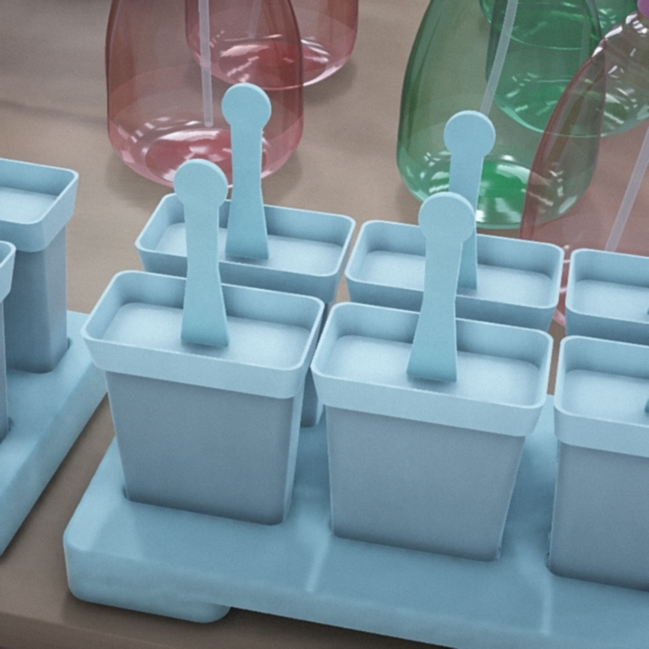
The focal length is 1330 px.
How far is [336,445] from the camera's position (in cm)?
36.7

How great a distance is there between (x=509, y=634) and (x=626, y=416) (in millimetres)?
68

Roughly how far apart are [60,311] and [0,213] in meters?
0.041

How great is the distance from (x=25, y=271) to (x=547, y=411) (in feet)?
0.575

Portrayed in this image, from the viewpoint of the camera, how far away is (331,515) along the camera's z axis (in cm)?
38.9

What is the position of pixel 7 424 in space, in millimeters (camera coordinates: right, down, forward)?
(-101, 32, 422)

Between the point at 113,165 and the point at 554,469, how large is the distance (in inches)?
11.07

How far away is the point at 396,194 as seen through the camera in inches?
23.31

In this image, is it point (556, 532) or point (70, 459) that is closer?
point (556, 532)

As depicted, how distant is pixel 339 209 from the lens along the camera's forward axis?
1.903 feet

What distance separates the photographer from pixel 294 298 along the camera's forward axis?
14.81 inches

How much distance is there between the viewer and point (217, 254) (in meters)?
0.352

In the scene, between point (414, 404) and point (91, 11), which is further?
point (91, 11)

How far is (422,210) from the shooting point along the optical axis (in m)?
0.330

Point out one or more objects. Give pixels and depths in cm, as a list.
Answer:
- light blue kitchenware (425,350): 35.4 cm

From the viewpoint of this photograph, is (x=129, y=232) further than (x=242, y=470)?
Yes

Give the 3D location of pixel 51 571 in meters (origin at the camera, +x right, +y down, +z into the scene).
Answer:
(-0.083, 0.075, 0.403)

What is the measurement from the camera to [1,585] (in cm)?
39.8
